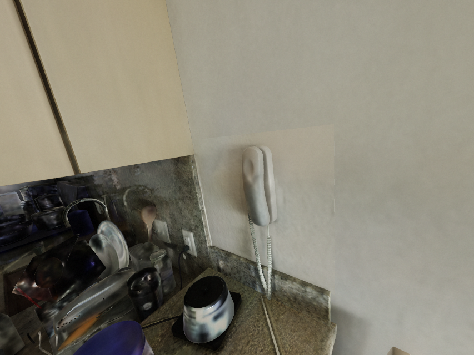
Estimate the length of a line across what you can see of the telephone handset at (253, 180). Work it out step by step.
Actual size: about 20.6 cm
Opposite edges: (250, 147), (258, 225)
Apparent size = sqrt((258 - 250)^2 + (225 - 147)^2) = 78 px
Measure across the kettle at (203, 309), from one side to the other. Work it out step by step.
Actual size: about 13.8 cm
Opposite edges: (183, 309), (234, 309)
Apparent size = 234 - 183 = 51 px
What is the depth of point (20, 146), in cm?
33.9
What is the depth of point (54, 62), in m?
0.35
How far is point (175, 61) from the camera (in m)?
0.56
